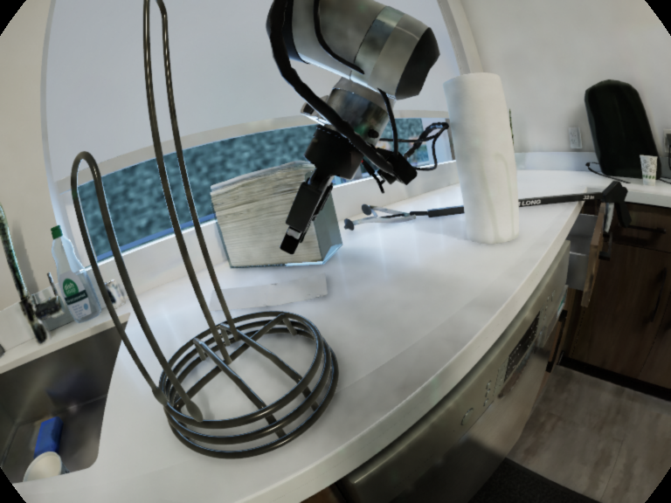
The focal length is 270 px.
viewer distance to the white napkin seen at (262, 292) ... 414 mm
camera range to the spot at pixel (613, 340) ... 670 mm
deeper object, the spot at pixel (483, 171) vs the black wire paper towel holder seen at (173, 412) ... the spot at pixel (483, 171)
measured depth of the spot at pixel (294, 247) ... 370 mm
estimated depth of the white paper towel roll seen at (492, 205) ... 389 mm
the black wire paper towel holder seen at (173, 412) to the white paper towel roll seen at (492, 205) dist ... 479 mm
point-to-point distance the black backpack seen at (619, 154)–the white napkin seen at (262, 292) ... 1512 mm
